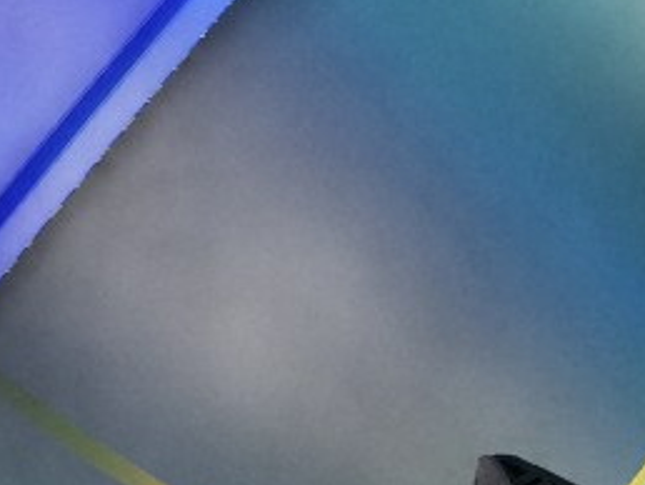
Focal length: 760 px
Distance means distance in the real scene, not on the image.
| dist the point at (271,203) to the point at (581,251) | 0.105 meters |
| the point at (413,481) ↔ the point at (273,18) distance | 0.154 meters |
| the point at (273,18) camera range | 0.198 meters |
